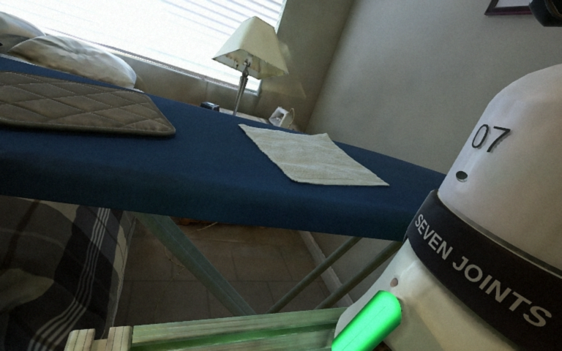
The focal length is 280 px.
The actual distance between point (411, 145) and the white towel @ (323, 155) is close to 82.5 centimetres.
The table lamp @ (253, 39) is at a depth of 133.8 centimetres.
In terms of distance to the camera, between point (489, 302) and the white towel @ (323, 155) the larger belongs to the white towel @ (323, 155).
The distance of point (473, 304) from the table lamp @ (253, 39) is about 141.4 centimetres.
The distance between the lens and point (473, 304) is 14.3 centimetres.
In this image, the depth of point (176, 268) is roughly 136.5 centimetres.
